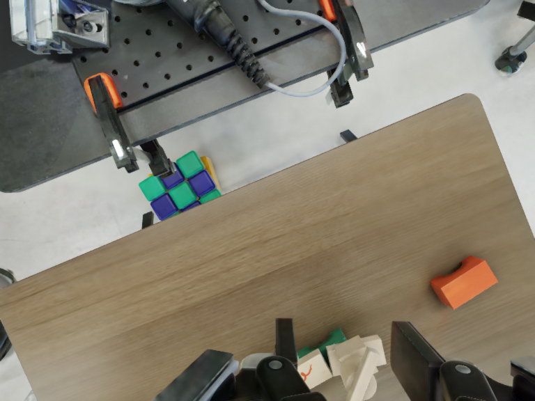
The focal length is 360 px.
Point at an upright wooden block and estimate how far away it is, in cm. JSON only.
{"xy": [352, 362], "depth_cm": 34.6}
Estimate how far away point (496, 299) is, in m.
0.433
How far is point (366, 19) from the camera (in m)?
0.397
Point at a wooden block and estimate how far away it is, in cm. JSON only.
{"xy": [343, 349], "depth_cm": 37.2}
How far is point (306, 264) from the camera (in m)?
0.429
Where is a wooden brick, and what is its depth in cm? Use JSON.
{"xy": [362, 373], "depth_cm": 31.8}
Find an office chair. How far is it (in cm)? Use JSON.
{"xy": [510, 55], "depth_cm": 103.6}
